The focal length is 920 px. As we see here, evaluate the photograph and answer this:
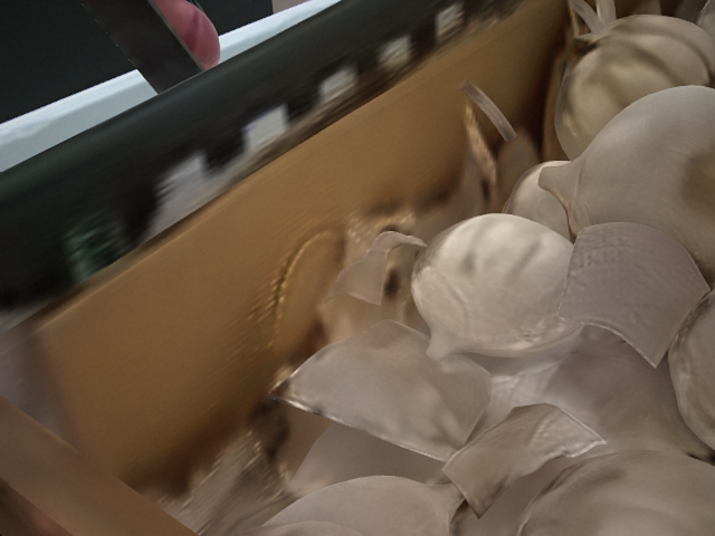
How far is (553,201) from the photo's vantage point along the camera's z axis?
0.255m

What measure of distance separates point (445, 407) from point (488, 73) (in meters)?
0.094

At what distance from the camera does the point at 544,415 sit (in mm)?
199

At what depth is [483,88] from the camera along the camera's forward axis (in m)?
0.253

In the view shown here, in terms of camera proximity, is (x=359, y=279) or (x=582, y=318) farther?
(x=359, y=279)

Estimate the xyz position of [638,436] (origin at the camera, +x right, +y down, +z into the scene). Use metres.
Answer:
(0.063, 0.038, 0.208)

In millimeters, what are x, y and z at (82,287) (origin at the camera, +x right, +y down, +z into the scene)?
(-49, 3, 164)

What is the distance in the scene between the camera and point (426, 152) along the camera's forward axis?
23.9 cm

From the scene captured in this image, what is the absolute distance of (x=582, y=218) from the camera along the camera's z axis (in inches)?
8.88

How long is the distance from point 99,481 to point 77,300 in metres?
0.063

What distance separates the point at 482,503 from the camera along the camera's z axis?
0.187 m

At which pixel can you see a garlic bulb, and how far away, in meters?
[483,265], 0.225 meters

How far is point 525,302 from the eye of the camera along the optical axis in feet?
0.726

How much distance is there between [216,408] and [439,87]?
9.9 cm

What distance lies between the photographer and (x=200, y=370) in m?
0.192

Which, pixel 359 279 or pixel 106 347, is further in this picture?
pixel 359 279

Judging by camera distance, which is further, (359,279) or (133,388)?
(359,279)
